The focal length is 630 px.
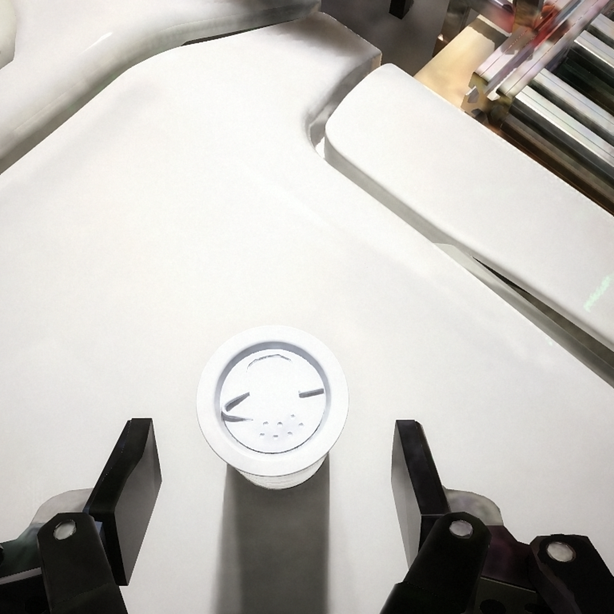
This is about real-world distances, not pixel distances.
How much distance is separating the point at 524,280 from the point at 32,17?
10.73 inches

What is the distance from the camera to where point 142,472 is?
15.5 cm

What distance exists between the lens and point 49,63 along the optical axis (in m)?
0.30

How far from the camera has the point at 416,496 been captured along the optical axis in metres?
0.14

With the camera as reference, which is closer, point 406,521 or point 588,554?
point 588,554

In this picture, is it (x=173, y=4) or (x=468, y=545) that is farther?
(x=173, y=4)

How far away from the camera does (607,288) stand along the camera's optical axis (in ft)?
1.04

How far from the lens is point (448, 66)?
52.0cm

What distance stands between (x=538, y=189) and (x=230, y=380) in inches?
10.08

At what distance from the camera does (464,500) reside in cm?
14.5

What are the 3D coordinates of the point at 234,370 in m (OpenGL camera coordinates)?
(-0.020, -0.017, -0.173)

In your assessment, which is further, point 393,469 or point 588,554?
point 393,469

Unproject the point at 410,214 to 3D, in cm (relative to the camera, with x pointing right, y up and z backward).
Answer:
(5.1, 4.5, -31.0)

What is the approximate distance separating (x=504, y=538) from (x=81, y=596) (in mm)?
85

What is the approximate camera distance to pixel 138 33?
320mm

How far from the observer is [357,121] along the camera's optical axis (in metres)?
0.34

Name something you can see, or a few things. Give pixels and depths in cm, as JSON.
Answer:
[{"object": "small white cylinder shaker", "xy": [256, 408], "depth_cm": 17.0}]

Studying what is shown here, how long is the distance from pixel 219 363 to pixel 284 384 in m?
0.02
